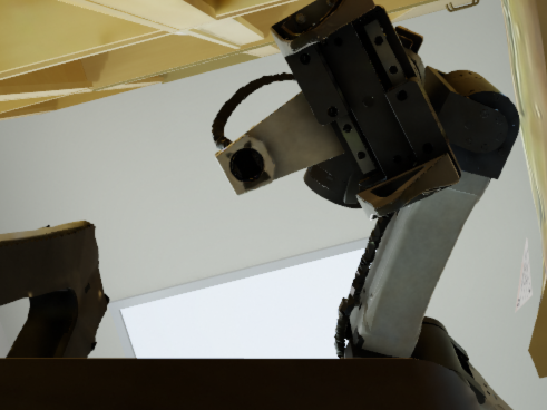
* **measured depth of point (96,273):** 11.4 cm
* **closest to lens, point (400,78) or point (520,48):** point (400,78)
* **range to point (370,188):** 40.6 cm
